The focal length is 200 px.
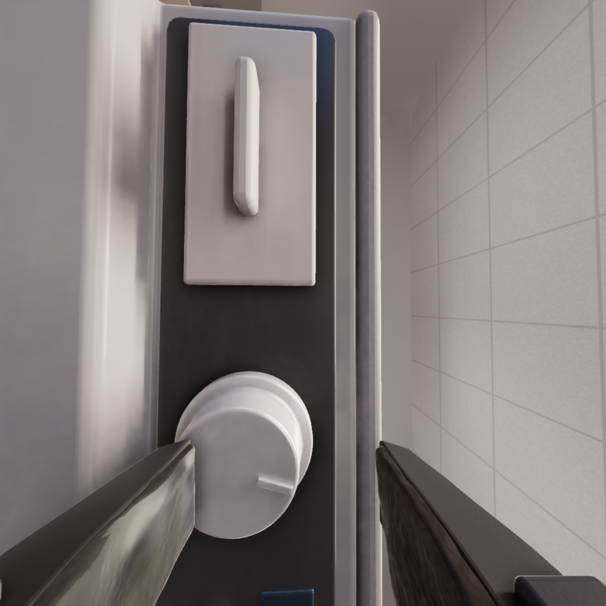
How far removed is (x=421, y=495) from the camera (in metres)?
0.040

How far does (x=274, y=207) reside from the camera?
0.257 feet

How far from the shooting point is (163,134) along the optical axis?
84 millimetres

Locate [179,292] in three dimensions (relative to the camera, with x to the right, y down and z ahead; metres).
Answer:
(-0.049, -0.004, 0.080)

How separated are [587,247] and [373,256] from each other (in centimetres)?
193.4

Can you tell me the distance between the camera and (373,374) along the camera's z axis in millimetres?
84

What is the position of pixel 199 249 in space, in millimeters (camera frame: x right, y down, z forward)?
(-39, -20, 77)

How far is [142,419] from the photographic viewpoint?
0.079 m

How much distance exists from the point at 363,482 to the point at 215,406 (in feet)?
0.225

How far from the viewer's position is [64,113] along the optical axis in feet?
0.214

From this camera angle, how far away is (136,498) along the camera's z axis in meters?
0.039

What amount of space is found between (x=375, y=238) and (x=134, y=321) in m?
0.099

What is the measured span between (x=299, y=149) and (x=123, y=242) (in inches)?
2.88

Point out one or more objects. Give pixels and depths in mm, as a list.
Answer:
- grey laundry machine dial (239, 422): 62 mm

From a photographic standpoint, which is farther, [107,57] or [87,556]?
[107,57]

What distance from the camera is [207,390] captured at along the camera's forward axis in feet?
0.242

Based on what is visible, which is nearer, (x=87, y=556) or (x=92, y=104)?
(x=87, y=556)
